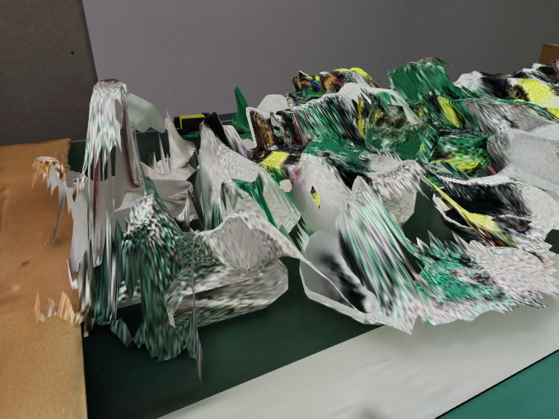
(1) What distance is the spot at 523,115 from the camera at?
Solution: approximately 270 mm
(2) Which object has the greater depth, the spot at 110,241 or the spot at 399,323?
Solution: the spot at 110,241
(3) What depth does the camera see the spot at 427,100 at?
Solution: approximately 306 mm
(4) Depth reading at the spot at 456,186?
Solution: approximately 248 mm
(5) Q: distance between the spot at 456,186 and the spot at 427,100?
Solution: approximately 88 mm
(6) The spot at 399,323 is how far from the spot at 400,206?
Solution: approximately 82 mm
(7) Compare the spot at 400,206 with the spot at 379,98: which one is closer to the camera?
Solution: the spot at 400,206
